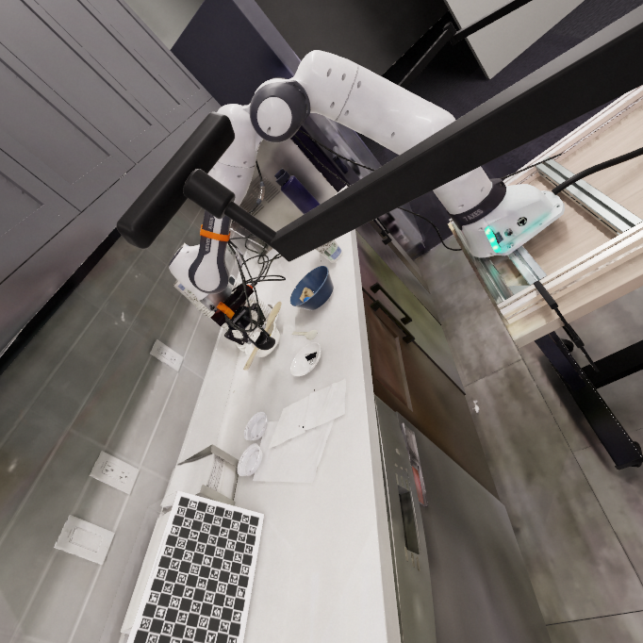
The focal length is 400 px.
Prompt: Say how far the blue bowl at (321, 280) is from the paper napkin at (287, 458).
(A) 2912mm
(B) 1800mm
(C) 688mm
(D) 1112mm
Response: (C) 688mm

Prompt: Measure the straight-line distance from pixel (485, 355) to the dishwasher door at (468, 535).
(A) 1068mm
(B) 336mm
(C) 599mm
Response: (A) 1068mm

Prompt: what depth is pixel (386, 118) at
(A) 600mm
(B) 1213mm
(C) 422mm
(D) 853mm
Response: (D) 853mm

